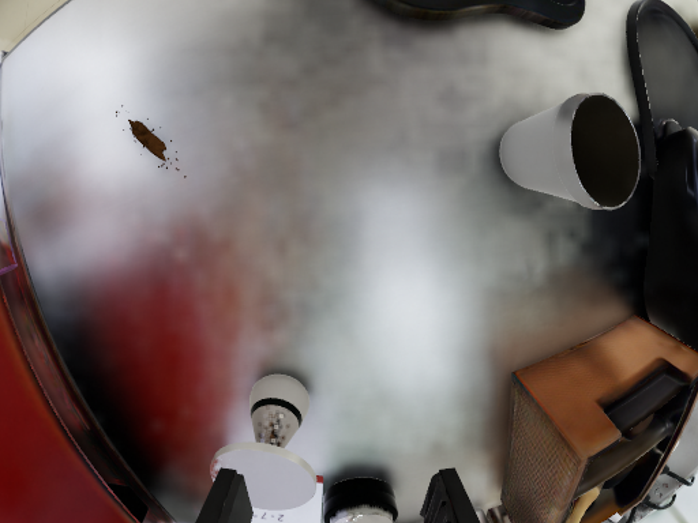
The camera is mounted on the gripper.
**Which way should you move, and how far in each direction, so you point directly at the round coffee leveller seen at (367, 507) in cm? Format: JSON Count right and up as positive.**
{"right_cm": 2.6, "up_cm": -13.2}

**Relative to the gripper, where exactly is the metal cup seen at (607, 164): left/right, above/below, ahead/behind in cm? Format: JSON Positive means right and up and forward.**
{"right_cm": 14.8, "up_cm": 14.3, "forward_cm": 4.8}

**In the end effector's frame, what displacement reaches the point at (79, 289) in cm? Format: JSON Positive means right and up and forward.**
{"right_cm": -20.6, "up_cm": 5.8, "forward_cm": 10.6}

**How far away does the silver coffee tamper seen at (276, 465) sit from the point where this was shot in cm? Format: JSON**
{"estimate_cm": 13.5}

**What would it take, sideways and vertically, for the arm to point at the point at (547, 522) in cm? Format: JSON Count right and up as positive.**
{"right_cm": 16.7, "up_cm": -11.6}

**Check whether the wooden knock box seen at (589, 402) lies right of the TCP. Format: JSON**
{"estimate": true}

